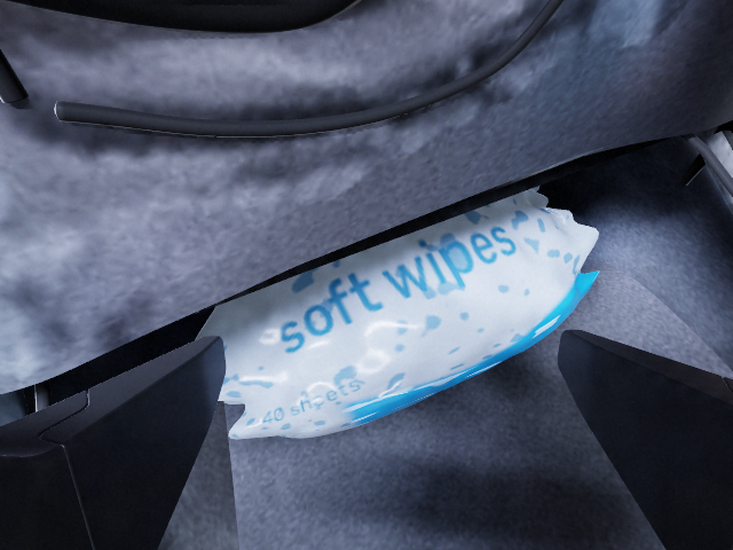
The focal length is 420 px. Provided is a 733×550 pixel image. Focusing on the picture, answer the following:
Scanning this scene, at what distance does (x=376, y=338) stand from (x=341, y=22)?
130 millimetres

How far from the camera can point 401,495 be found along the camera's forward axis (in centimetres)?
18.5

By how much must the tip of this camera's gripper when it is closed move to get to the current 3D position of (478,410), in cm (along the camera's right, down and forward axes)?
(4.6, 4.5, 9.3)

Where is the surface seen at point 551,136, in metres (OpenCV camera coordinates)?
(0.063, -0.047, 0.143)

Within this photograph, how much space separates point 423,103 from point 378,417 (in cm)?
14.4

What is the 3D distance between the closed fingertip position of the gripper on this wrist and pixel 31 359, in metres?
0.095

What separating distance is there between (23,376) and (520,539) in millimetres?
183

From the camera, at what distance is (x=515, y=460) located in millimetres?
189

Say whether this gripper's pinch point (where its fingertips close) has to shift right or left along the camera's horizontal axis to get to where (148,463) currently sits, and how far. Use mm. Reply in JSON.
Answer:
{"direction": "left", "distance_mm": 45}

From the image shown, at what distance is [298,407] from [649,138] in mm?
179

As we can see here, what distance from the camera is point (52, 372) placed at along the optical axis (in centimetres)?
11.6

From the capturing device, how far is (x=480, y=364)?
0.202 m

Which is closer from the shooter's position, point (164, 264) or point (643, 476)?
point (643, 476)

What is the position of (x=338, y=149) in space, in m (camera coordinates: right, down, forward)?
(-0.007, -0.033, 0.111)

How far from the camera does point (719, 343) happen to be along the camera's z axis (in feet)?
0.777

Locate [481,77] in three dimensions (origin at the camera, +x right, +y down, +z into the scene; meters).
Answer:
(0.030, -0.052, 0.111)

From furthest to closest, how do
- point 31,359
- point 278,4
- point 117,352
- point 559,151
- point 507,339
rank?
point 117,352 → point 507,339 → point 559,151 → point 31,359 → point 278,4

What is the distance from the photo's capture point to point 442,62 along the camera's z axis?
105mm

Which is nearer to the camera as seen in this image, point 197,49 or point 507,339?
point 197,49

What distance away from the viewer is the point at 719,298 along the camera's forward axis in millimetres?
238

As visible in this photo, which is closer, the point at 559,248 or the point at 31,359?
the point at 31,359

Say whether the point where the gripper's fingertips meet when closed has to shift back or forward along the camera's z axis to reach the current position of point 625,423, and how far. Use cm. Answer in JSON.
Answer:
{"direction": "back", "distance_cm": 2.4}

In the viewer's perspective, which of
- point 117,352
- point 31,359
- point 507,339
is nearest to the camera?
point 31,359

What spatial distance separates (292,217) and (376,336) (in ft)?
0.284

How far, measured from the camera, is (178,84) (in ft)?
0.281

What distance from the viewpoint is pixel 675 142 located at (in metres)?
0.237

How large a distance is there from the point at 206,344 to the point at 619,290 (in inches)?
8.80
